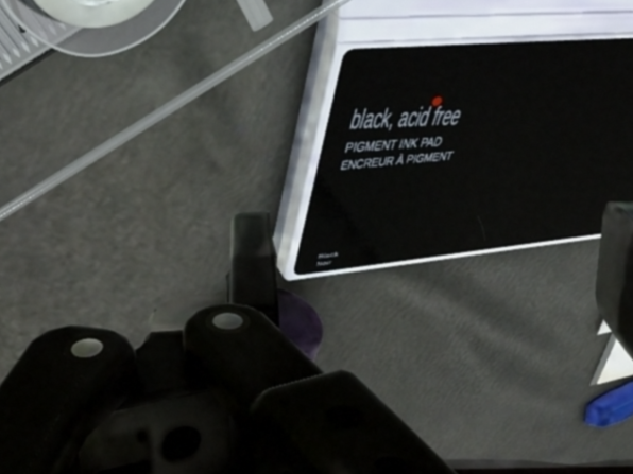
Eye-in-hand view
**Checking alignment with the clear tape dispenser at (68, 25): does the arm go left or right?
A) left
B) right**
A

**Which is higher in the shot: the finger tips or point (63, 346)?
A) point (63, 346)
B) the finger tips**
B

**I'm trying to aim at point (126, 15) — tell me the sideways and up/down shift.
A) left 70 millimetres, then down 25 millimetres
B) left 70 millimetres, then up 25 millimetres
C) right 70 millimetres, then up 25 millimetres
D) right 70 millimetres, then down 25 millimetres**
B

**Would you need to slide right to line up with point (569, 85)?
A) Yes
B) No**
A

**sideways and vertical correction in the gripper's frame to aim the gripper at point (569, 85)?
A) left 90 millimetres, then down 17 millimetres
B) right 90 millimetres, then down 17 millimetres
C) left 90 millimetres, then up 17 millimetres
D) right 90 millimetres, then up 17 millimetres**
B

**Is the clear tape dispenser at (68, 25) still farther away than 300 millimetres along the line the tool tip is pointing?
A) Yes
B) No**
B

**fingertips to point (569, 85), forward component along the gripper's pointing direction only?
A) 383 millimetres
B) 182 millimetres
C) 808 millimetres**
B

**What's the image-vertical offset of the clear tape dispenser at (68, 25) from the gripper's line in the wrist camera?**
Up 19 millimetres.

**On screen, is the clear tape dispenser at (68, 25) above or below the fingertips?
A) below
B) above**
B

